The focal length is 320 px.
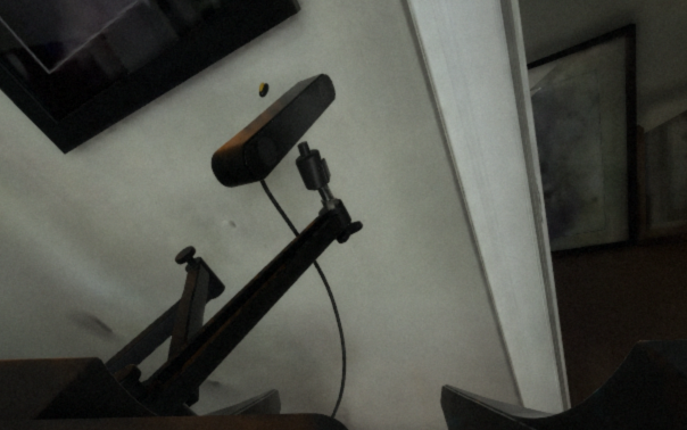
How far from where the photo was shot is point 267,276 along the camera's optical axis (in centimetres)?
28.9

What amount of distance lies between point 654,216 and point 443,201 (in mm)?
1290

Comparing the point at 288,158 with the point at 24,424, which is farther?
the point at 288,158

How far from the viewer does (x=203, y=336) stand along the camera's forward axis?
24.7 cm

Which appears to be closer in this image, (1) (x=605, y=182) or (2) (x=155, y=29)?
(2) (x=155, y=29)

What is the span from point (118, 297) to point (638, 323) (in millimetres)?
1641

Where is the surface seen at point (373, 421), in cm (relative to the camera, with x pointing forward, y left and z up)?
(103.4, -9.8, -68.2)

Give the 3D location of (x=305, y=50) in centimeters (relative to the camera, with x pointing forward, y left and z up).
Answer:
(43.2, 5.0, 21.2)

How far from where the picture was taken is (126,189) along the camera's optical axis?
631 mm

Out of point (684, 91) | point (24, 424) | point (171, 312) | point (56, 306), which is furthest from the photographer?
point (684, 91)

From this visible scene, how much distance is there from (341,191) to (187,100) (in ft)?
0.902

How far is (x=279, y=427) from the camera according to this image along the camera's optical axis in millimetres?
36

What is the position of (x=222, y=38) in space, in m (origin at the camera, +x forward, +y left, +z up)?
(0.420, 0.154, 0.222)

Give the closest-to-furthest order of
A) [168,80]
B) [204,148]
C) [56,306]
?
[168,80] < [204,148] < [56,306]

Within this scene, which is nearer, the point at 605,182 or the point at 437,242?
the point at 437,242

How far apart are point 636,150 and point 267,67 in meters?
1.340

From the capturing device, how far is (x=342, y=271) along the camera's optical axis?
654mm

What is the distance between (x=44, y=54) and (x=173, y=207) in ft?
0.942

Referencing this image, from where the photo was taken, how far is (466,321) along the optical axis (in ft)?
2.212

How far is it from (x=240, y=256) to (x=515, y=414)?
0.656 m

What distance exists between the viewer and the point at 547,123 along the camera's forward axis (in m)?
1.204

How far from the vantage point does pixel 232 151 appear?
0.745ft

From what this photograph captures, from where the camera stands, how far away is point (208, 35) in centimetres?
42.2
